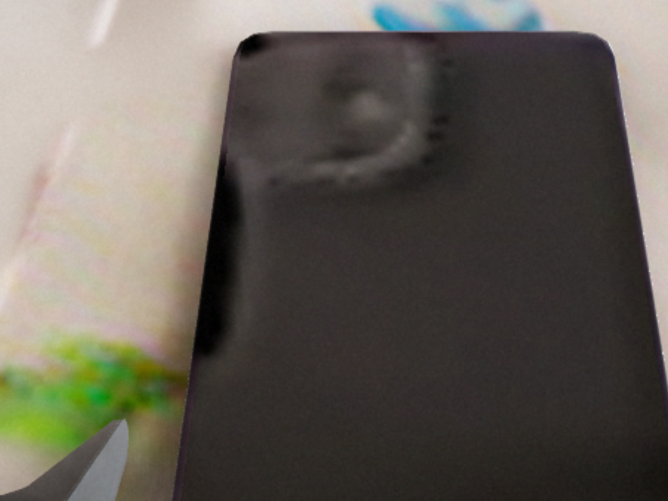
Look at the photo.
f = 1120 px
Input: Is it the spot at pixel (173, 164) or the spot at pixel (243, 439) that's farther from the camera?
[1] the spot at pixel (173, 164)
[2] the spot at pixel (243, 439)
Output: [1] the spot at pixel (173, 164)
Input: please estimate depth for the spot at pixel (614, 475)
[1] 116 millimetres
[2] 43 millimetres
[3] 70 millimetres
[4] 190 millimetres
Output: [4] 190 millimetres
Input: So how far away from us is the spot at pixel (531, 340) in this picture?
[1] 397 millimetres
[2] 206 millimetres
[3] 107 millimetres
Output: [2] 206 millimetres
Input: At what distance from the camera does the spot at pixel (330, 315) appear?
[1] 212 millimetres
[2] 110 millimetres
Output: [1] 212 millimetres
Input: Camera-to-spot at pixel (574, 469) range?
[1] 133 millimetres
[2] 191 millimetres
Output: [2] 191 millimetres
